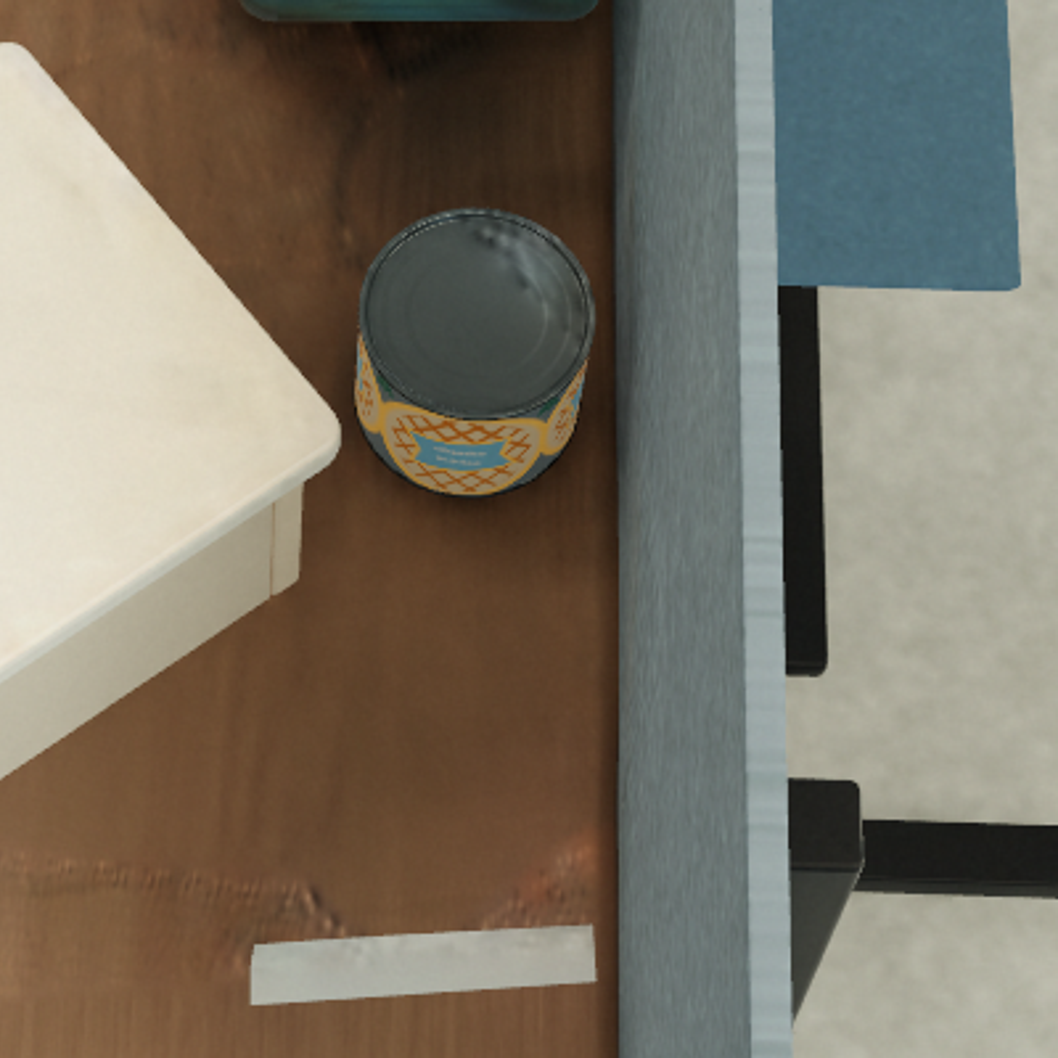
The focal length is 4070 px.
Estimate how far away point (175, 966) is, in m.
1.090
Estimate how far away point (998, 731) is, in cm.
182.1
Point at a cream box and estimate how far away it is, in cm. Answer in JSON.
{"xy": [14, 342], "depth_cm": 105.2}
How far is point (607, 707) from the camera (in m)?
1.121
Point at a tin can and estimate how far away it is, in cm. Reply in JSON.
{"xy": [509, 406], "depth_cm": 109.9}
